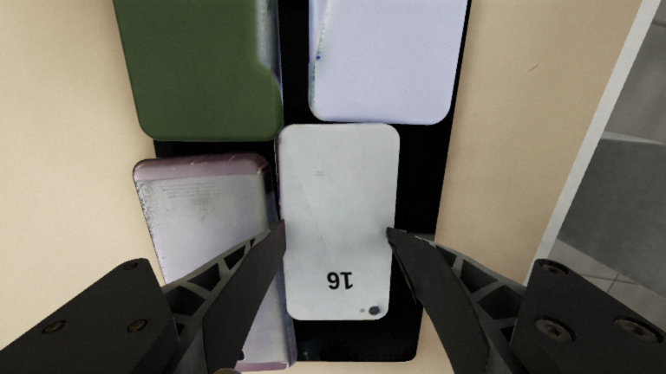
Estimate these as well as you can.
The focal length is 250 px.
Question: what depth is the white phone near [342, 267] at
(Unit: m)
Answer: 0.134 m

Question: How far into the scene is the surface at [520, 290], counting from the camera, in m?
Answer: 0.069 m

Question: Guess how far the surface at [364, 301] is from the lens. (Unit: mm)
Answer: 141 mm

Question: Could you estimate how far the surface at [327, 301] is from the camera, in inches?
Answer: 5.6 in

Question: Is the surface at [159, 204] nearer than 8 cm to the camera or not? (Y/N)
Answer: N

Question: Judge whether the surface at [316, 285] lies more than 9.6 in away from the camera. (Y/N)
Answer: N

